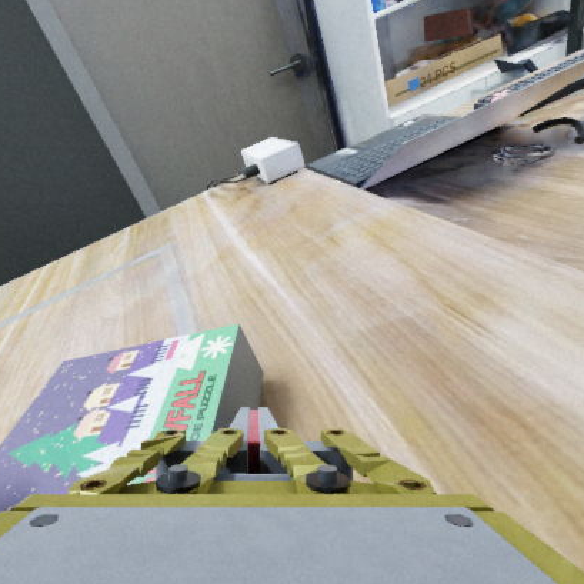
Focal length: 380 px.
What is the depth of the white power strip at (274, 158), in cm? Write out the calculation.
True size: about 7.7 cm
Edge pixels: (257, 166), (299, 148)
Size in pixels = sqrt((299 - 257)^2 + (166 - 148)^2) = 46 px
Distance = focal length * true size / size in pixels = 380 * 7.7 / 46 = 63.6 cm
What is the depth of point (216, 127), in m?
1.82
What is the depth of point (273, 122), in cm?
188.6
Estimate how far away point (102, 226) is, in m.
1.84
